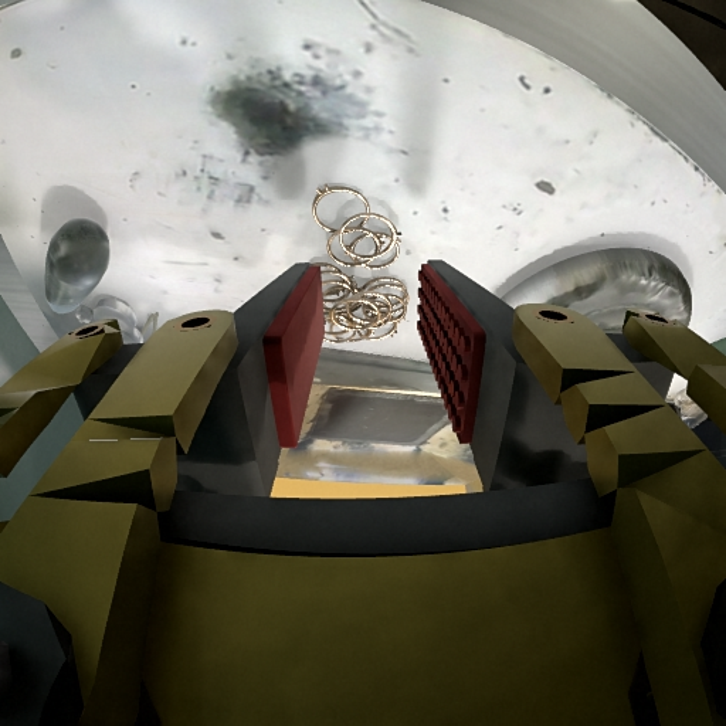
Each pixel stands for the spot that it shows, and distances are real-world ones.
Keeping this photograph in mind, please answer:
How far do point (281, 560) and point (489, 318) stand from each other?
50 millimetres

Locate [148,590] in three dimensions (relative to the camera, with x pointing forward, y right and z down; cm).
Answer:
(1.6, -1.2, 1.3)

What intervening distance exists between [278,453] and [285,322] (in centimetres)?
2.3

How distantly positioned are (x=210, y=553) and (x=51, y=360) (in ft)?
0.12

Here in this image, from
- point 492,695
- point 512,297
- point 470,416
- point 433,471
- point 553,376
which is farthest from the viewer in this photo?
point 433,471

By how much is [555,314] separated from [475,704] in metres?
0.05

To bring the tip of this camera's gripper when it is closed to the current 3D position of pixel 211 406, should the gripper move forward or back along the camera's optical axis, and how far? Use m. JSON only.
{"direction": "back", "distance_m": 0.063}

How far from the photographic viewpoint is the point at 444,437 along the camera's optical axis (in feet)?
1.40

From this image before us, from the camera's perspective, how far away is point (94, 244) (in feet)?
0.34

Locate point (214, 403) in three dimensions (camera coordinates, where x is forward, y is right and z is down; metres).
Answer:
(0.045, -0.019, 0.005)

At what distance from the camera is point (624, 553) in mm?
16

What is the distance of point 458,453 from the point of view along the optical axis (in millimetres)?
440

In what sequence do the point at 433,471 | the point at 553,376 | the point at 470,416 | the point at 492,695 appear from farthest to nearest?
the point at 433,471, the point at 470,416, the point at 553,376, the point at 492,695

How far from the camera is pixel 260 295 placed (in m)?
0.07

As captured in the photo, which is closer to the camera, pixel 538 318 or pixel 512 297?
pixel 538 318

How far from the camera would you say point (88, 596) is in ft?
0.04

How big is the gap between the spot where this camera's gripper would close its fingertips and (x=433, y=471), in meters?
0.42

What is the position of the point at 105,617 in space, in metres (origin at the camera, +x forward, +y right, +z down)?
(0.011, -0.011, 0.011)

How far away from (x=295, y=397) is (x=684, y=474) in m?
0.06

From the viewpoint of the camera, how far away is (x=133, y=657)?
0.01m

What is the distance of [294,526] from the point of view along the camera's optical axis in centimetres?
2.3

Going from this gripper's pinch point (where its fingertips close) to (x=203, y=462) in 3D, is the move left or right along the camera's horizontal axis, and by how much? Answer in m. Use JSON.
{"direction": "left", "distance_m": 0.025}

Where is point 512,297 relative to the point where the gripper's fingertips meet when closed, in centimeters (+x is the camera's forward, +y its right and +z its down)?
(4.0, 6.1, -1.0)

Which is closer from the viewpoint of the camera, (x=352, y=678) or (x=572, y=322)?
(x=352, y=678)

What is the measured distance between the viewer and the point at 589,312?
13.9cm
